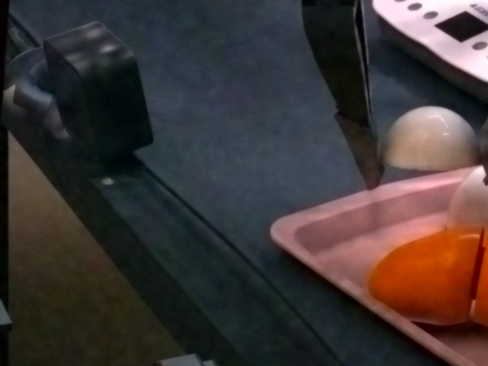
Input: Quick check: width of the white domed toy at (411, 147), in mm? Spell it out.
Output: thirty-six millimetres
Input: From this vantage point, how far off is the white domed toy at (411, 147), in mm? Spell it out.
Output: seven hundred eighteen millimetres
